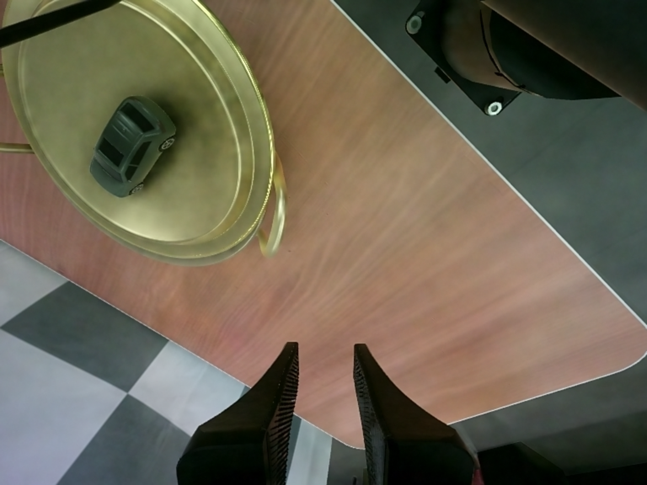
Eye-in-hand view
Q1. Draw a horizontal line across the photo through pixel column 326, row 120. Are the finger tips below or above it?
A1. below

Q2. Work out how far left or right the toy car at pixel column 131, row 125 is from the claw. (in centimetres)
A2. left: 9.9 cm

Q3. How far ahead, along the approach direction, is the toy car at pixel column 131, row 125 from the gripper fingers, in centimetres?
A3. ~2.6 cm

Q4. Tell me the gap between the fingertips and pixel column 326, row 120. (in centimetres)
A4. ~16.8 cm

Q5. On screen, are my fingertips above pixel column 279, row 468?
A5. yes

